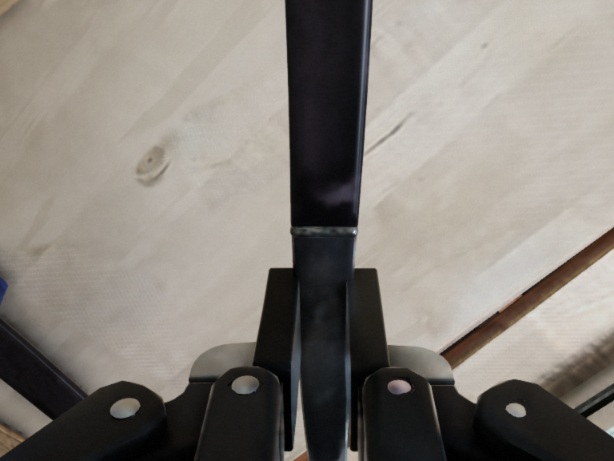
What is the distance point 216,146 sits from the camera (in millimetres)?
308

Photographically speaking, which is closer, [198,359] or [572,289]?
[198,359]

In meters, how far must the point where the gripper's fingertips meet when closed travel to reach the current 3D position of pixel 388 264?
0.184

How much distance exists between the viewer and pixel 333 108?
122 mm

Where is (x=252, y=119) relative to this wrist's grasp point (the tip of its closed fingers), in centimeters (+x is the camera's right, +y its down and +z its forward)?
(-3.0, -6.9, 14.8)

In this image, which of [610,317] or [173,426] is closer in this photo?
[173,426]

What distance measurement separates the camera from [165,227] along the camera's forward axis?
1.082 feet

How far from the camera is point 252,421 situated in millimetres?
100

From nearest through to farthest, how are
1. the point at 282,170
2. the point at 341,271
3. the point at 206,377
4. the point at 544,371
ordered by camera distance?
the point at 206,377, the point at 341,271, the point at 282,170, the point at 544,371

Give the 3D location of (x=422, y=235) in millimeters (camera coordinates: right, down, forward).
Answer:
(59, 3, 324)

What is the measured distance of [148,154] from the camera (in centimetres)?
31.2

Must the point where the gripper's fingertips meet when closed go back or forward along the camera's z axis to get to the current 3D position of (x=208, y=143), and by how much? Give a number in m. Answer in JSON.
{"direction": "forward", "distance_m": 0.155}

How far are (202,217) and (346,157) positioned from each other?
0.684 ft

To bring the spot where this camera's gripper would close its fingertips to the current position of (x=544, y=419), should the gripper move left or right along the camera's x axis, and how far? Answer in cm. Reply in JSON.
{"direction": "right", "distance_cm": 3.3}

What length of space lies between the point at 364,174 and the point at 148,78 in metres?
0.109

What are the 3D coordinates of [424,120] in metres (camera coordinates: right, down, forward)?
(0.055, -0.051, 0.297)

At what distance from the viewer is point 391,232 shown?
12.77 inches

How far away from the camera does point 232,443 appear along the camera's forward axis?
96mm

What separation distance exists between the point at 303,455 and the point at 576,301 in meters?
1.434

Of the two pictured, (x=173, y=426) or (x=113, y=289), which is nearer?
(x=173, y=426)

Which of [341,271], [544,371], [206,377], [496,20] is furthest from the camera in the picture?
[544,371]

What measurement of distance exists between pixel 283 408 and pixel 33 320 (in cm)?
28.3

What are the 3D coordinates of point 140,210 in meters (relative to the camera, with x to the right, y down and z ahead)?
(-0.084, -0.010, 0.326)

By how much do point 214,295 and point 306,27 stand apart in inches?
9.74

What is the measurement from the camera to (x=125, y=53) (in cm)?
29.0

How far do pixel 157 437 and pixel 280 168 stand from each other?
21.9 centimetres

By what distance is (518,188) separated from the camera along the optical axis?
0.310 metres
